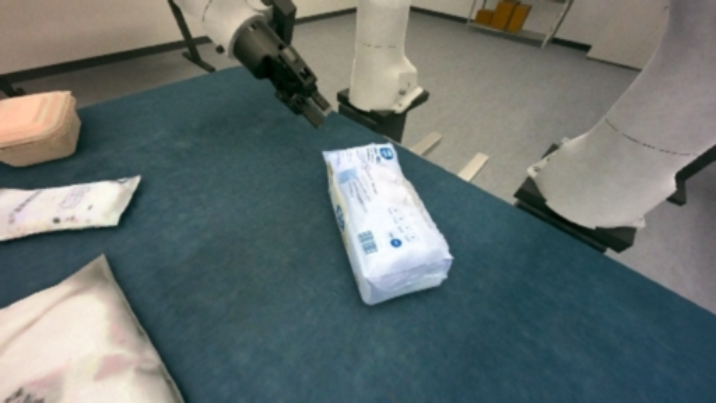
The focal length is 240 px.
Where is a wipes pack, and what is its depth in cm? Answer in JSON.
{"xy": [392, 237], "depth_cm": 26.6}
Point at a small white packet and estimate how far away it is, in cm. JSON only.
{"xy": [104, 203], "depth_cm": 37.4}
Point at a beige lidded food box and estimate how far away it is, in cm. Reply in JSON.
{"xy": [38, 149], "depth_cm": 43.5}
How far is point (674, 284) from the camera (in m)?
1.147
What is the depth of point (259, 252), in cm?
35.3
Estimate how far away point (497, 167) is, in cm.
167.5
